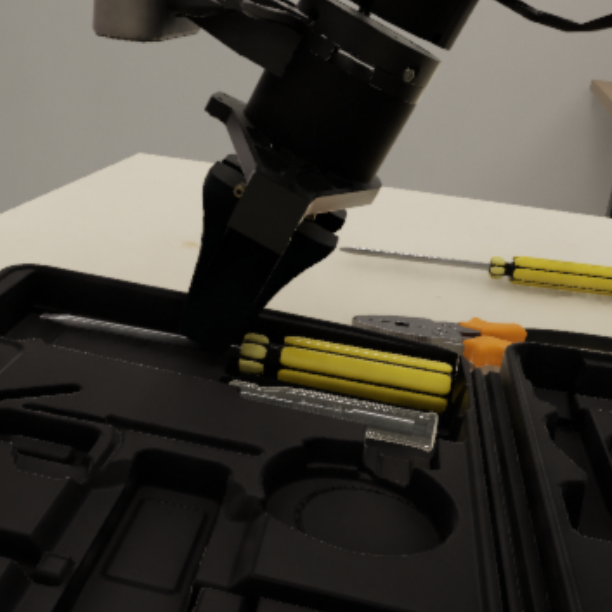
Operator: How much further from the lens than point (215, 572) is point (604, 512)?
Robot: 78 millimeters
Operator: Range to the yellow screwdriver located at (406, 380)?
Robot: 371 millimeters
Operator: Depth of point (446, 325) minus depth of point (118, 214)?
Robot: -167 millimeters
